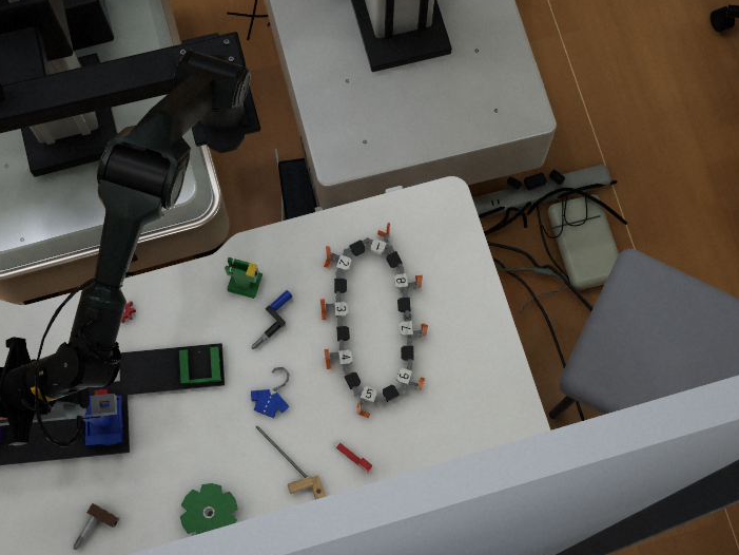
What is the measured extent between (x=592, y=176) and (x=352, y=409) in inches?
44.54

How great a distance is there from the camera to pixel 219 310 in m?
1.915

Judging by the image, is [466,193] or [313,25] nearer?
[466,193]

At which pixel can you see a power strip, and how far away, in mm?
(523, 193), 2737 mm

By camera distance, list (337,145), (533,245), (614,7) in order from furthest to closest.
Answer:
(614,7), (533,245), (337,145)

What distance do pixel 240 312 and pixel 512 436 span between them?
0.479 meters

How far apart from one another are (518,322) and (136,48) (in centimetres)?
102.6

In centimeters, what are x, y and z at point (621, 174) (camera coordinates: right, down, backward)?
(59.6, -24.3, -278.2)

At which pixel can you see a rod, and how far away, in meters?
[292,486], 1.811 meters

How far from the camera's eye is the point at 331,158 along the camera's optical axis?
235.4cm

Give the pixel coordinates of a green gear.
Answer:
[209, 497]

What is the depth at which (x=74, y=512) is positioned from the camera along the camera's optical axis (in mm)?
1817

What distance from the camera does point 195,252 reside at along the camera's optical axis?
8.090 ft

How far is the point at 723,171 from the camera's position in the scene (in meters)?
2.785

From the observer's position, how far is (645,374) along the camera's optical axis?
2.192 meters

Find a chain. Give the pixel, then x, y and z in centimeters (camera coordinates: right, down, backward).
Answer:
[355,382], at (-2.2, 16.5, -185.2)

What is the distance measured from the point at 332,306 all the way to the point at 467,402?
264 mm

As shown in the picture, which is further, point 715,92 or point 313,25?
point 715,92

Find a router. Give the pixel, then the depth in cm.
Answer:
(582,262), 267.4 cm

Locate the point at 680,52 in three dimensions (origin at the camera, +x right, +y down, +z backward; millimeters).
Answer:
(762, -551, -2880)

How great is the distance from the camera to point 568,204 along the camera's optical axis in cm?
271.7

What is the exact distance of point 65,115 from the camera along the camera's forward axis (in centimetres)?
188.4

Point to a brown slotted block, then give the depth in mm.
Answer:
(99,511), 1798 mm
